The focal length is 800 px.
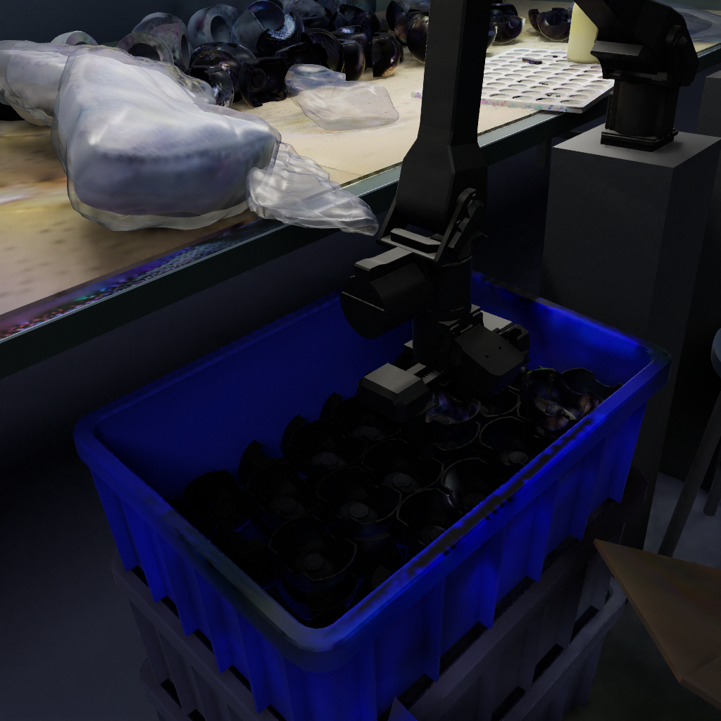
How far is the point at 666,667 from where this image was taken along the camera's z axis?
1.160 meters

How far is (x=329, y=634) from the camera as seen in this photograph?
57.1cm

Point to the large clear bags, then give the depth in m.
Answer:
(104, 132), 0.597 m

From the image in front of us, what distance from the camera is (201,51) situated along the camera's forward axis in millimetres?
1222

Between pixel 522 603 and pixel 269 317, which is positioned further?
pixel 269 317

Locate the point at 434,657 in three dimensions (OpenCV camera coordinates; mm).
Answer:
(65, 261, 706)

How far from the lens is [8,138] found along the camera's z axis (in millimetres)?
1016

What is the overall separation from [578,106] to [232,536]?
68.6 cm

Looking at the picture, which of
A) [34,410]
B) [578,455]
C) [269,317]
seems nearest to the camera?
[578,455]

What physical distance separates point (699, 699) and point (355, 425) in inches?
25.64

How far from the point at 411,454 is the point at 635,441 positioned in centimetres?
24.3

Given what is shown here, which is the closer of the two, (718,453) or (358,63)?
(358,63)

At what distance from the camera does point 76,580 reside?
1.349 meters

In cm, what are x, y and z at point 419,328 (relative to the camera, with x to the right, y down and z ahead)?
(5.6, -3.0, 75.9)

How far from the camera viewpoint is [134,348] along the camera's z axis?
6.697ft

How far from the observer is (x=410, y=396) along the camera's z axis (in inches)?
28.83

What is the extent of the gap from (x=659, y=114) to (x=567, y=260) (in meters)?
0.188

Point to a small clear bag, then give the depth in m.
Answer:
(351,110), 0.984 m

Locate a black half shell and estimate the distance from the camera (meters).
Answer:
(324, 561), 0.771 meters

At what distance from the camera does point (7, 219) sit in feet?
2.470
